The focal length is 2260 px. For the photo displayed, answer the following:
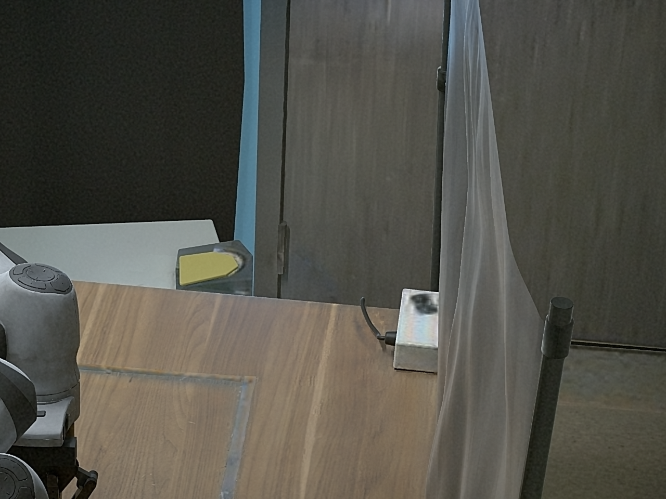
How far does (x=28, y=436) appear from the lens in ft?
8.212

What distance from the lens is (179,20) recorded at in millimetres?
4381

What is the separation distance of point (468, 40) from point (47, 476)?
0.709m

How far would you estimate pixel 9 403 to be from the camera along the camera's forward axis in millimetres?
2341

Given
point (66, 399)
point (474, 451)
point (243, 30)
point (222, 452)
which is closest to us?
point (474, 451)

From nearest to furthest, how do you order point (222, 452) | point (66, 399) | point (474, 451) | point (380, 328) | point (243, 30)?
point (474, 451) → point (66, 399) → point (222, 452) → point (380, 328) → point (243, 30)

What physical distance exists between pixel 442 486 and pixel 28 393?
1.603 ft

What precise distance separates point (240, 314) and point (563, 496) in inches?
49.93

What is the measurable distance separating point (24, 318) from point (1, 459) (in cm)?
26.3

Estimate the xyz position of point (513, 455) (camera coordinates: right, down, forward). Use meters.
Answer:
(0.149, 0.170, 1.861)

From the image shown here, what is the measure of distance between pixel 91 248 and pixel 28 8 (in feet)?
1.590

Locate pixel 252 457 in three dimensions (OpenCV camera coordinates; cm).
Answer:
(-10.7, 27.7, 299.5)

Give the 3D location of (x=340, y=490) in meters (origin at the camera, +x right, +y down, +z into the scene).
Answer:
(0.010, 0.315, 2.943)

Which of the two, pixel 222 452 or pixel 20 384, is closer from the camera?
pixel 20 384

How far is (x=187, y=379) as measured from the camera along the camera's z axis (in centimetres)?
313.7

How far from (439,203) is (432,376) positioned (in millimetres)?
340

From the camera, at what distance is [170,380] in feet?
10.279

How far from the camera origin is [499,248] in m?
2.097

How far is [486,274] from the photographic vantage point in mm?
2294

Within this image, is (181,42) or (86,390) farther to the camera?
(181,42)

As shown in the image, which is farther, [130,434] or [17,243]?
[17,243]

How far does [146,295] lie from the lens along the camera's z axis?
3.307 meters

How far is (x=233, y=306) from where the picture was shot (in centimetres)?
329.2
